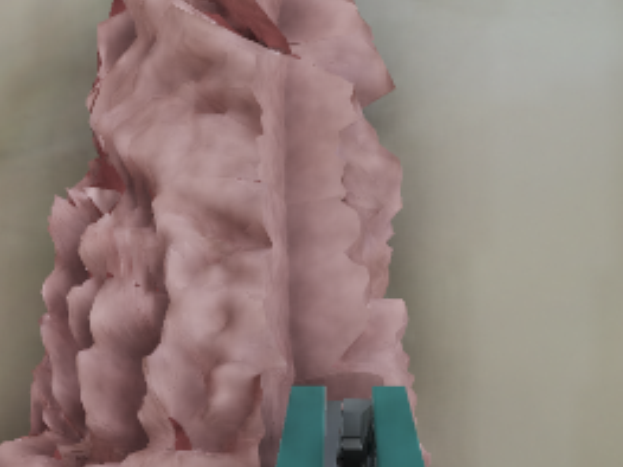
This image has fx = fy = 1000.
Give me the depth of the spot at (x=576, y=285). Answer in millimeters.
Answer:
167 mm.
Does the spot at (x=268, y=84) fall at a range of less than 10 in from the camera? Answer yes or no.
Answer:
Yes.
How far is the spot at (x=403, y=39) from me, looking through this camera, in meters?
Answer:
0.18 m.
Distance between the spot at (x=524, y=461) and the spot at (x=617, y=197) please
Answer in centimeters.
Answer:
5 cm.
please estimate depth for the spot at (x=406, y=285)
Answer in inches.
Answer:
7 in.
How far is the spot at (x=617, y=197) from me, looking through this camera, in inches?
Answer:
7 in.
